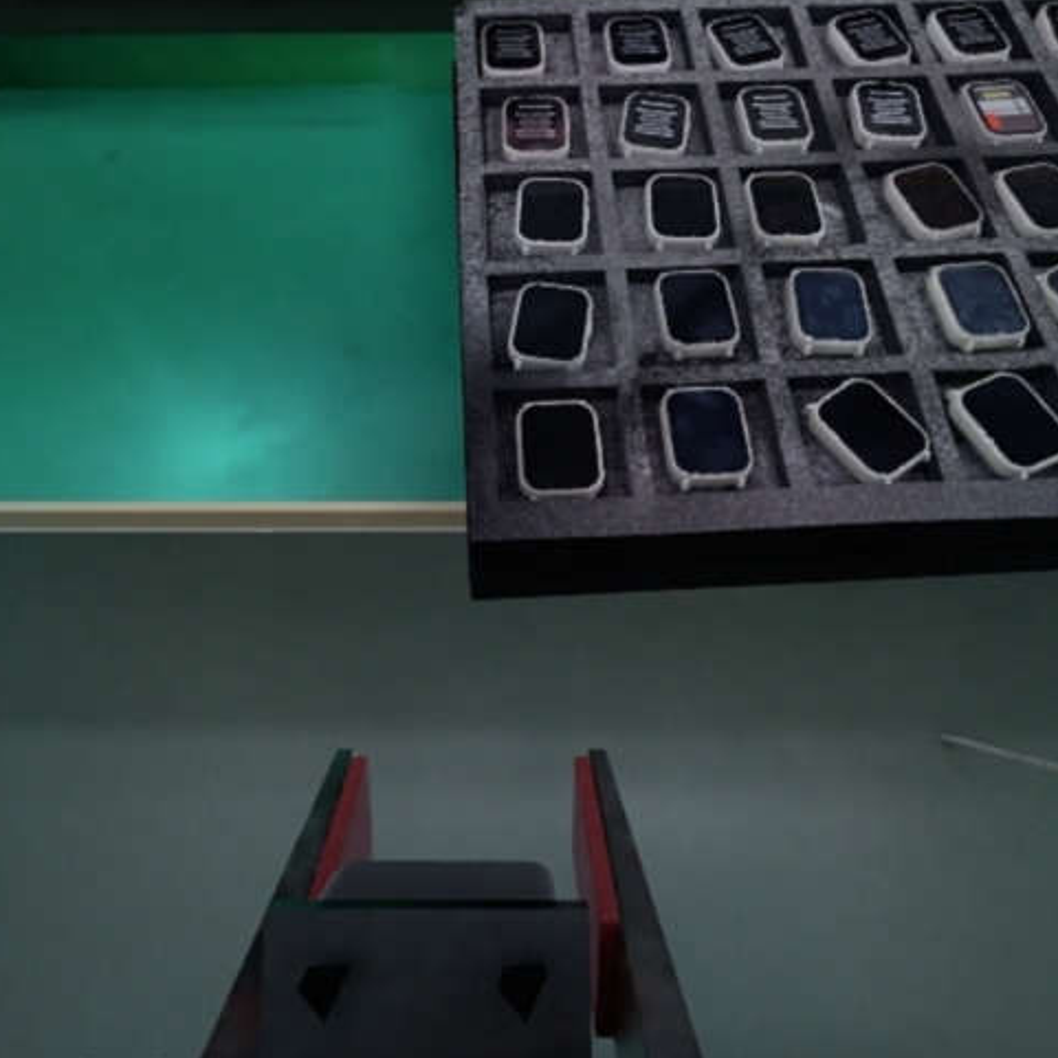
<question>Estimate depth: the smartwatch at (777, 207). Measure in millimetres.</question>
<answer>About 406 millimetres</answer>
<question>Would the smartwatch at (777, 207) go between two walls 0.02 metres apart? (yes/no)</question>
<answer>No</answer>
